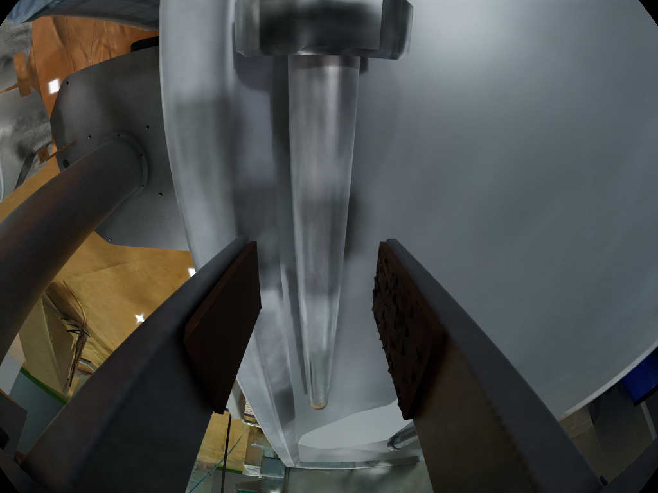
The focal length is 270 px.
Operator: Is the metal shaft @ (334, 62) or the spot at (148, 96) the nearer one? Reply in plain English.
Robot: From the camera's viewpoint, the closer of the metal shaft @ (334, 62) and the spot at (148, 96) is the metal shaft @ (334, 62).
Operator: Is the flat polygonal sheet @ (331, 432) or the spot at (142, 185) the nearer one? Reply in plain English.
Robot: From the camera's viewpoint, the closer of the flat polygonal sheet @ (331, 432) and the spot at (142, 185) is the flat polygonal sheet @ (331, 432).
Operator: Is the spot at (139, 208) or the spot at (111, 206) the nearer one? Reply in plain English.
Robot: From the camera's viewpoint, the closer of the spot at (139, 208) and the spot at (111, 206) is the spot at (111, 206).
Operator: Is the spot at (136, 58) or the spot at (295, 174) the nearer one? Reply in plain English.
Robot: From the camera's viewpoint, the closer of the spot at (136, 58) and the spot at (295, 174) is the spot at (295, 174).
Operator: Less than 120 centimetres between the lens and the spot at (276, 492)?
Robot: Yes.
